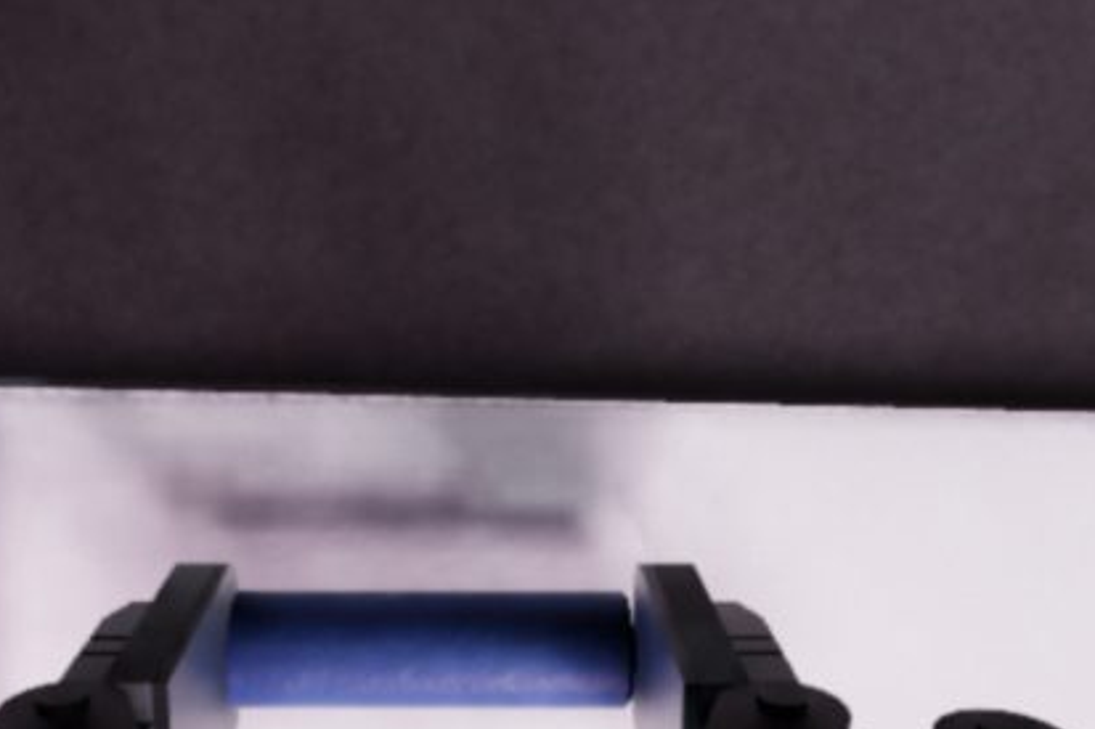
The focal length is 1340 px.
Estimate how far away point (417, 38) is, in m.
0.175
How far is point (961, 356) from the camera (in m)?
0.182
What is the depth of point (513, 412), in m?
0.177
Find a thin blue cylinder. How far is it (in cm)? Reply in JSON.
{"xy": [269, 658], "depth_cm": 15.9}
